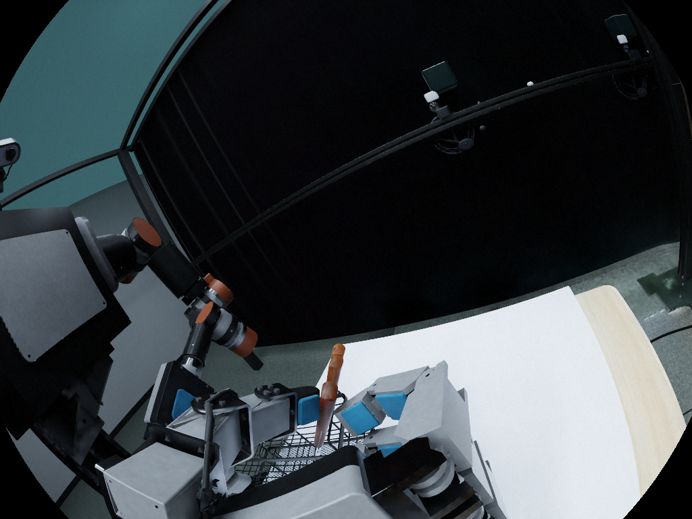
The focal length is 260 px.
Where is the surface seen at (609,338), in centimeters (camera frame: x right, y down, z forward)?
(38.1, 11.5, 22.7)

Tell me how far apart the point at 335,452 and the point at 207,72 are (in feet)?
5.53

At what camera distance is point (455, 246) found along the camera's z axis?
3.642ft

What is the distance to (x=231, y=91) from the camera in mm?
1073

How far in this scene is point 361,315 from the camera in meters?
1.50

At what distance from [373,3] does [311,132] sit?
2.187ft

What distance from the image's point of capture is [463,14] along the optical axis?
615 mm

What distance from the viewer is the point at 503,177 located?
35.08 inches

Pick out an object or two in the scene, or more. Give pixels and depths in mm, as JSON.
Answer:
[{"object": "black wire utensil holder", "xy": [314, 457], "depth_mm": 194}]

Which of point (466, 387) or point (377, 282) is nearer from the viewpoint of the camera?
point (466, 387)

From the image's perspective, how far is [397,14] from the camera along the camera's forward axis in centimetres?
70.3

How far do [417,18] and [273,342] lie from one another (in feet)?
7.32

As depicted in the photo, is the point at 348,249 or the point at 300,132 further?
the point at 348,249

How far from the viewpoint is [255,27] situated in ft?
2.84

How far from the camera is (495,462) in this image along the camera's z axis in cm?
19.5

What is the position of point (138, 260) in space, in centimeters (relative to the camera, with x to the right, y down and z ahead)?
(-60.0, 0.3, 59.2)

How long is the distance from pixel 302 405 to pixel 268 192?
131.9 centimetres

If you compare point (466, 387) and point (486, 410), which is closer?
point (486, 410)
